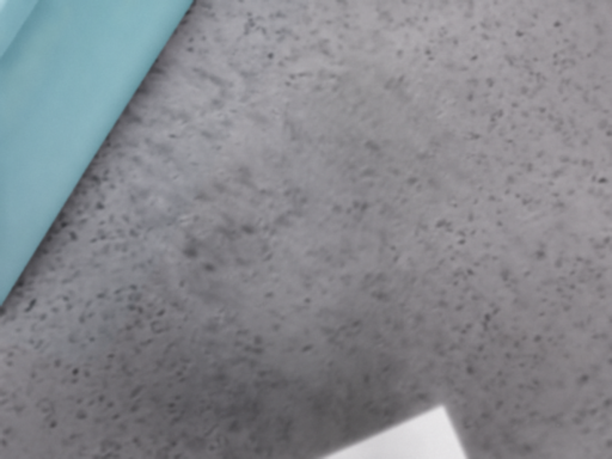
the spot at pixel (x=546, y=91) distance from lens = 0.233 meters
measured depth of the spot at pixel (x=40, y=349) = 0.212 meters
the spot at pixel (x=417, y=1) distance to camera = 0.238 meters
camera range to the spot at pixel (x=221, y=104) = 0.229 meters
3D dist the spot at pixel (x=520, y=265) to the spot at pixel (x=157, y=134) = 0.125 meters
